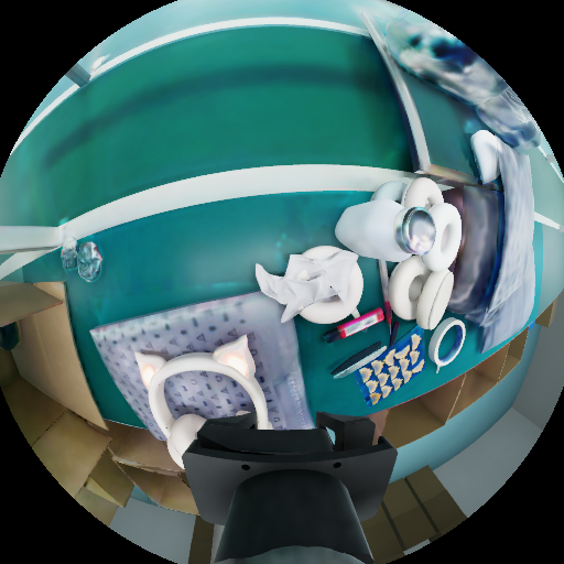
What is the distance between the camera and the white bottle @ [358, 227] in centimeters? A rough figure will do.
19 centimeters
What is the distance between the camera and the crumpled white sheet @ [339, 275] in centimeters? A rough figure will do.
23 centimeters
What is the distance between the camera and the point at [346, 440] in centimeters? A rough figure will do.
9 centimeters
What is the distance between the camera and the point at [303, 329] in centimeters? A rough figure will do.
27 centimeters
What is the distance between the camera and the white cat ear headphones @ [180, 431] in centimeters? A rough figure will do.
20 centimeters
What is the distance between the camera and the point at [142, 128] in centimeters? A rough figure will do.
21 centimeters
How far back from the lens is the point at [119, 449] in centimeters? A rough figure will do.
44 centimeters
